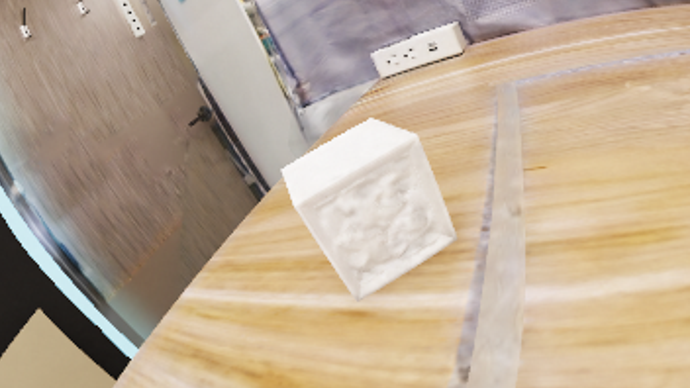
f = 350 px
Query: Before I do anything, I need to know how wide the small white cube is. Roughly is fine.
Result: About 0.05m.
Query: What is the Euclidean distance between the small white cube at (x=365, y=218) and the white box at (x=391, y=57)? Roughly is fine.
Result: About 0.45m.
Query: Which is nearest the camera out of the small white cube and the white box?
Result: The small white cube.
